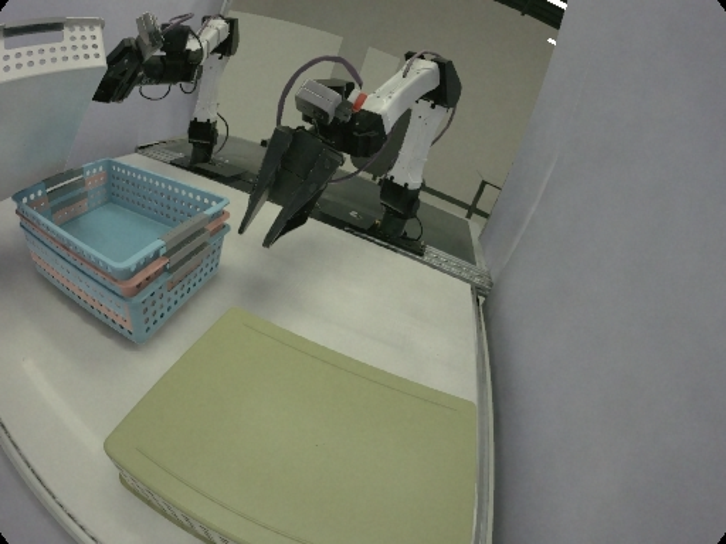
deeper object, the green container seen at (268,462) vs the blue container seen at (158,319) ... The blue container.
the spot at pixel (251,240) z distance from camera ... 0.562 meters.
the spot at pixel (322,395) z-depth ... 0.238 meters.
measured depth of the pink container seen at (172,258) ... 0.289 meters.
